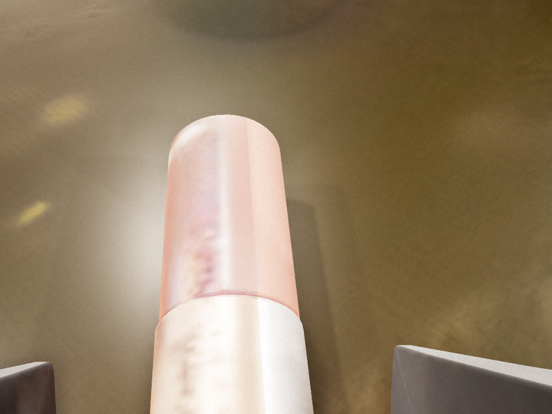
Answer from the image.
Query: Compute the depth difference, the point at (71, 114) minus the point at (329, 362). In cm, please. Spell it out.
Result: four centimetres
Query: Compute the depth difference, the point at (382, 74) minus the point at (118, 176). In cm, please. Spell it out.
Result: three centimetres
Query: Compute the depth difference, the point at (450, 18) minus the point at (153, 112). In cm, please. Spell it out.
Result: four centimetres
